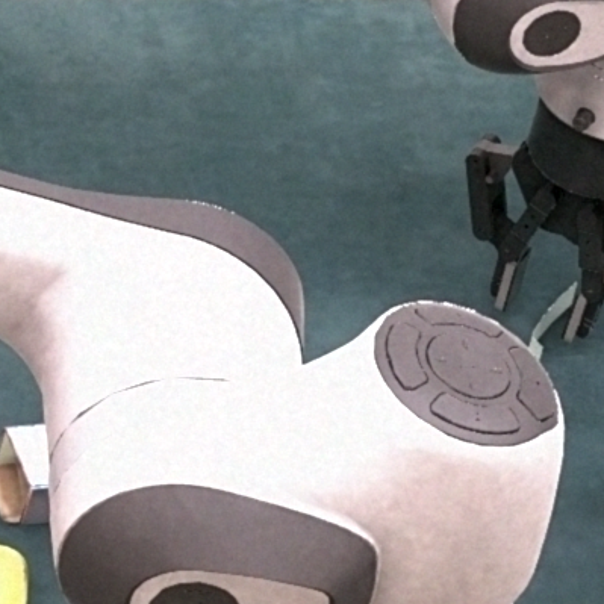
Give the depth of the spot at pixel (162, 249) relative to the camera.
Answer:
1.47 m.
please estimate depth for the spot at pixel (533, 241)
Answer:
2.43 m.
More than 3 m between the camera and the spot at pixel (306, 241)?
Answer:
Nope.
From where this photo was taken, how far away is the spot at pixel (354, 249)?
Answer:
2.40 m.
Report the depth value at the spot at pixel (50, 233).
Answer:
1.46 m.
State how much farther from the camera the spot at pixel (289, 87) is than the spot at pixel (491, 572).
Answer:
1.08 m.
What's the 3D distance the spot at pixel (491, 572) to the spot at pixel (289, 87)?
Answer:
1.10 m.
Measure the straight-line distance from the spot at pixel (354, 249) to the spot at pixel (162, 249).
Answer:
0.94 m.
